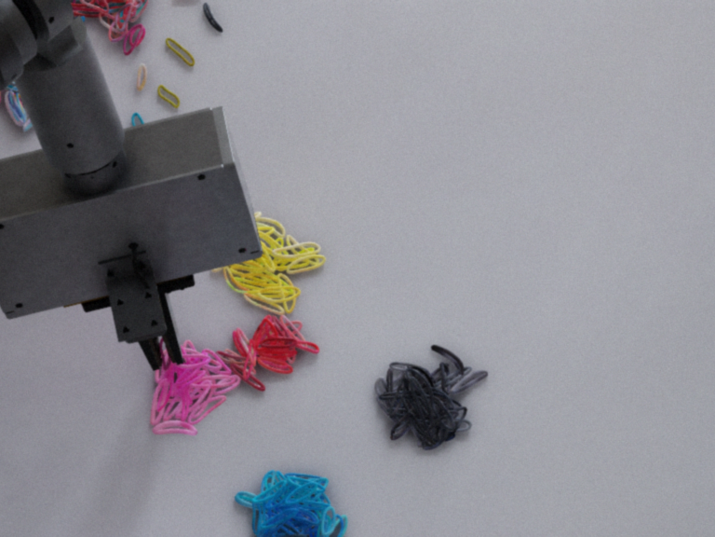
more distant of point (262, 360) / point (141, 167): point (262, 360)
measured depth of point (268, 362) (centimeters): 127.6
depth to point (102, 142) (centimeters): 106.9
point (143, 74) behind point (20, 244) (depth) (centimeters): 24.2
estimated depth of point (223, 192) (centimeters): 111.1
